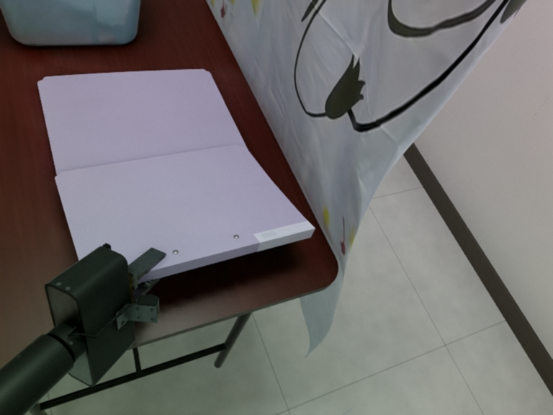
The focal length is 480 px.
How far away does the purple folder at [172, 193] sit from the point where this was shot? Give it in m. A rough figure will do. Return JSON.
Answer:
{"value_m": 0.7}
Could you estimate how far pixel [408, 156] is from the camera? Give it in m. A rough figure will do. Return JSON.
Answer:
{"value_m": 2.0}
Estimate depth: pixel [429, 289]. Give it in m. A rough figure will do. Return JSON.
Answer:
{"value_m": 1.7}
Which of pixel [482, 381] and pixel [129, 256] is at the greater distance from the camera? Return JSON.
Answer:
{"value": "pixel [482, 381]"}
what is distance of pixel [163, 129] to the camera
Give it in m. A rough figure will do. Return JSON.
Answer:
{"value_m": 0.8}
the depth at pixel [52, 178]? Give it in m. A rough figure will do. Return JSON.
Answer:
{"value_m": 0.8}
